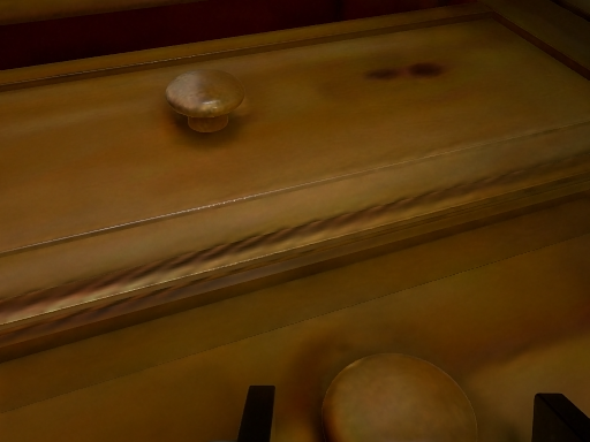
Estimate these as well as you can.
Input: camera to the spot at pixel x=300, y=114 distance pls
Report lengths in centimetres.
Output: Around 34.8 cm.
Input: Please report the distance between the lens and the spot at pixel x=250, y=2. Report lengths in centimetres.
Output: Looks like 64.7 cm.
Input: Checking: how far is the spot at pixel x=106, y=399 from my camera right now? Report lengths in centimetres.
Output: The camera is 18.3 cm from the spot at pixel x=106, y=399.
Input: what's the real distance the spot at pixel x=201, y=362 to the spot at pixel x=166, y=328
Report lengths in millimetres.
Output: Roughly 24 mm in a straight line.
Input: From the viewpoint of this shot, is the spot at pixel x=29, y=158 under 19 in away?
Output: Yep.
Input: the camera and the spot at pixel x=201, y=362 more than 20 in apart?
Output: Nope.
